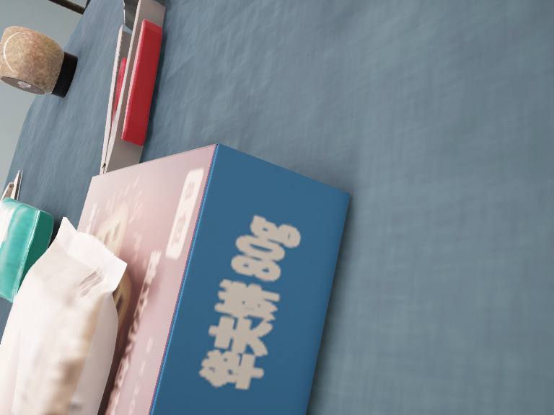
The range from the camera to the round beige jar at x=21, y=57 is 707 mm.
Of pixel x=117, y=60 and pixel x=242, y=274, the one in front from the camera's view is pixel x=242, y=274.
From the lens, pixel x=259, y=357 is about 143 mm away.
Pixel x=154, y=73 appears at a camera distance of 374 mm.
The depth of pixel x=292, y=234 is 150 mm.
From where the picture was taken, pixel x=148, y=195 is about 173 mm away.
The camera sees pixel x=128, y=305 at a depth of 160 mm.
